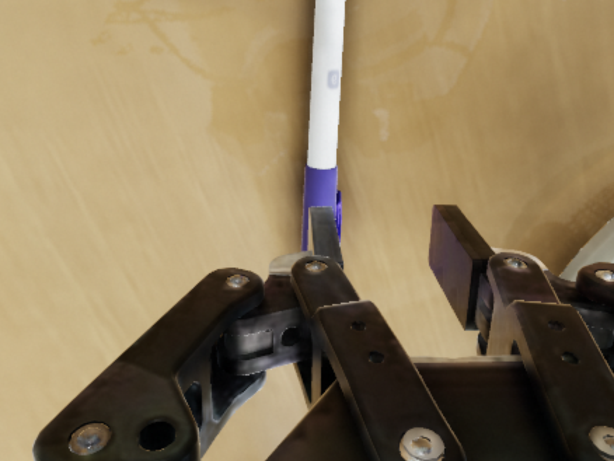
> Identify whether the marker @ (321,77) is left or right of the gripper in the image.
left
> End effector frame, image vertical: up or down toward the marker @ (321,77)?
up
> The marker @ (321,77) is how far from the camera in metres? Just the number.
0.20
